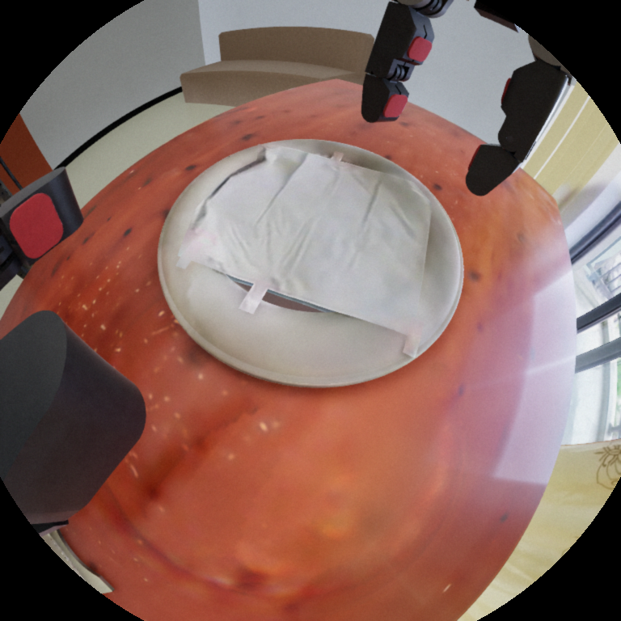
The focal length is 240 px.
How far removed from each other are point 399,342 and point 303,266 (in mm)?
72

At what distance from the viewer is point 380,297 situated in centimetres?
13.9

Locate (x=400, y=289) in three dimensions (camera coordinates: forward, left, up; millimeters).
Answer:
(141, -55, 13)

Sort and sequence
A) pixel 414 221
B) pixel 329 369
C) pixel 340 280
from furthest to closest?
pixel 414 221 → pixel 340 280 → pixel 329 369

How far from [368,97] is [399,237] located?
16.7cm

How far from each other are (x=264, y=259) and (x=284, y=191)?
0.219 feet

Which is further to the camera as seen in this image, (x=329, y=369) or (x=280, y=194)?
(x=280, y=194)

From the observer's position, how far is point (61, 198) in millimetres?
72

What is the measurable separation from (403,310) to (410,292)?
0.014 metres

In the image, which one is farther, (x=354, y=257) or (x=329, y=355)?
(x=354, y=257)

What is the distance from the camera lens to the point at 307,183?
17.7cm

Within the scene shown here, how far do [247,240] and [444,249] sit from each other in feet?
0.460

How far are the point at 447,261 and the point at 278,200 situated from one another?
5.18 inches

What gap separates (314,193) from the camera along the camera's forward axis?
17.2 centimetres

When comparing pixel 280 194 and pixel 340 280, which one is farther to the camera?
pixel 280 194

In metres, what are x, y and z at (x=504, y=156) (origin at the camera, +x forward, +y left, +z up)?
(0.120, -0.154, 0.122)

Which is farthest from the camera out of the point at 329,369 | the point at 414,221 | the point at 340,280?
the point at 414,221

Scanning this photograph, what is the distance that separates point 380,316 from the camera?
13.1 cm

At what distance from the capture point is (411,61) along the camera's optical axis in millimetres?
127

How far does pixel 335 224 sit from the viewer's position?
0.161 meters

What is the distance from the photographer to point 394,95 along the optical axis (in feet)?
0.526

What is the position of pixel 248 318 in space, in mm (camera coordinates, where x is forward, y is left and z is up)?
(126, 33, -5)

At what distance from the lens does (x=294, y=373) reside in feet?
0.395
